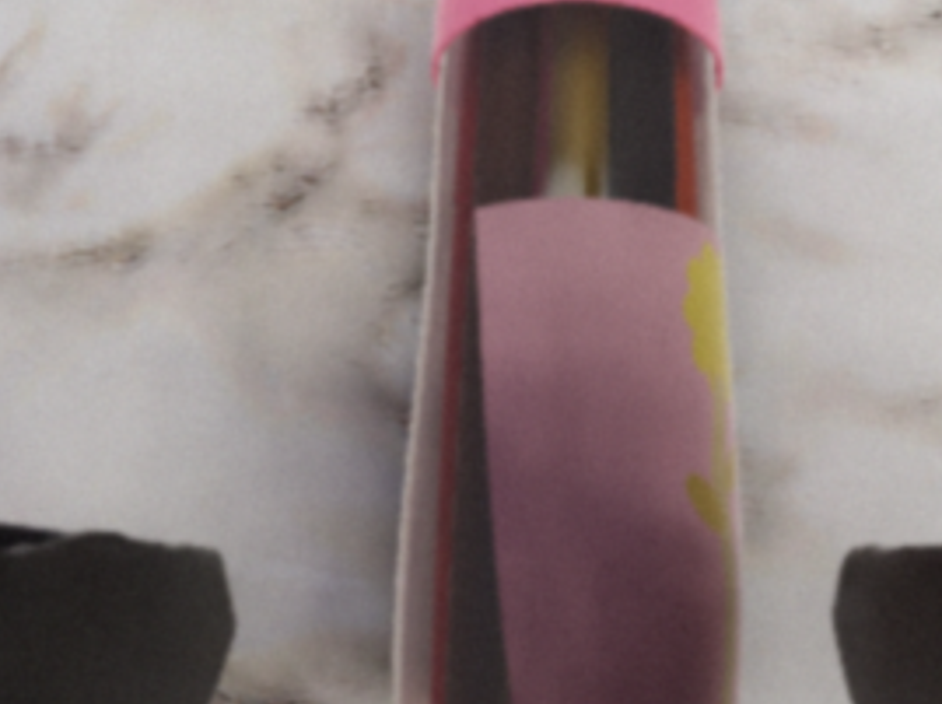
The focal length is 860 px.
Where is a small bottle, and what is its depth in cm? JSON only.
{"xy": [569, 138], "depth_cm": 9.9}
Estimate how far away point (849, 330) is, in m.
0.135
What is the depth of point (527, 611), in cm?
8.3
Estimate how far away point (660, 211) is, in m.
0.099
